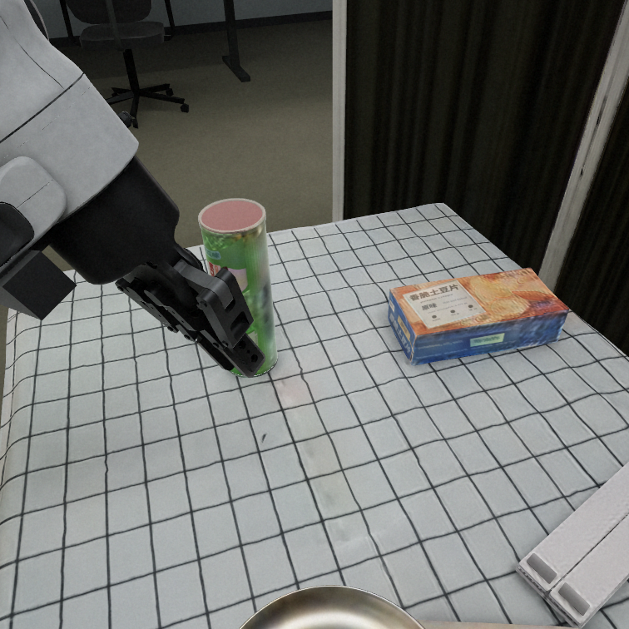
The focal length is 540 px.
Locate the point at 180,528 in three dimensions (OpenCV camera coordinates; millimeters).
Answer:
(-125, 199, 499)

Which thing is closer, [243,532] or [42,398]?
[243,532]

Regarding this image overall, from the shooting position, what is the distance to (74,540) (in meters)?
0.492

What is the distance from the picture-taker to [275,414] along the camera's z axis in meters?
0.603

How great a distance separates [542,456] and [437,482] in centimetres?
11.7

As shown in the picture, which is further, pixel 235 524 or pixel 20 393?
pixel 20 393

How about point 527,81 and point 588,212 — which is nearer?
point 527,81

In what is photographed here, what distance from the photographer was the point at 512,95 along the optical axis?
102.5cm

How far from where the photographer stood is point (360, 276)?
31.63 inches

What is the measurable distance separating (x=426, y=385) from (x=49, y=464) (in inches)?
16.42

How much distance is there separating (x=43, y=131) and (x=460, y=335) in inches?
19.57

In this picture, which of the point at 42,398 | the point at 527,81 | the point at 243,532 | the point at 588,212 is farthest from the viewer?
the point at 588,212

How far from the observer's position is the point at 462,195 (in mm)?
1178

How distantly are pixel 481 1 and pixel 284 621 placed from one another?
3.317ft

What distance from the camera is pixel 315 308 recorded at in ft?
2.439

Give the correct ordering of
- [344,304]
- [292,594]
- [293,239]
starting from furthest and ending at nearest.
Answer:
[293,239] → [344,304] → [292,594]

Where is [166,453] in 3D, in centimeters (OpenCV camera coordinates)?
(-15.5, 14.6, 56.4)

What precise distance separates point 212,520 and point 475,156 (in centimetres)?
91.0

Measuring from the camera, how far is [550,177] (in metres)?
1.102

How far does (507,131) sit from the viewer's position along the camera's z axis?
3.509 feet

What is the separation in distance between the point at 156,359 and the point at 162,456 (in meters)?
0.150

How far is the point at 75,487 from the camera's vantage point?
534mm

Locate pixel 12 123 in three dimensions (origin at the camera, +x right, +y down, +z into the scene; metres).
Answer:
(-0.145, -0.092, 0.259)
